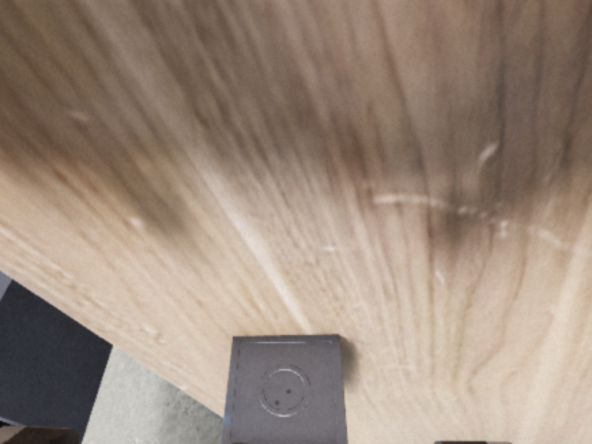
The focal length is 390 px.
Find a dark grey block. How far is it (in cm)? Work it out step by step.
Pixel: (263, 395)
Endpoints: (224, 407), (345, 407)
Apparent size = 345 - 224 = 121 px
Real size ≈ 5.2 cm
Depth = focal length * real size / apparent size = 390 * 5.2 / 121 = 16.8 cm
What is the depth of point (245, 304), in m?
0.171
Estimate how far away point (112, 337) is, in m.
0.201
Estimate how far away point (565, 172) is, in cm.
10.9
